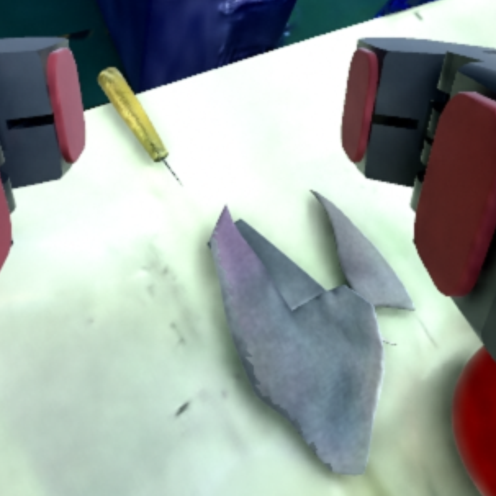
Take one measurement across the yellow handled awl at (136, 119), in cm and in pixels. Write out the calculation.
True size ≈ 9.7 cm
Opposite edges: (104, 70), (176, 179)
Size in pixels = sqrt((176 - 104)^2 + (179 - 70)^2) = 131 px
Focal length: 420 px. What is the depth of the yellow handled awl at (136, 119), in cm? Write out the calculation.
Distance = focal length * true size / size in pixels = 420 * 9.7 / 131 = 31.1 cm
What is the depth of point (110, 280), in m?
0.26
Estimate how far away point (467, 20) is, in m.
0.49
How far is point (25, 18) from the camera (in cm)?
146.3
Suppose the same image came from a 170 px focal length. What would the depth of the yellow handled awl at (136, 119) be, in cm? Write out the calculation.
Distance = focal length * true size / size in pixels = 170 * 9.7 / 131 = 12.6 cm
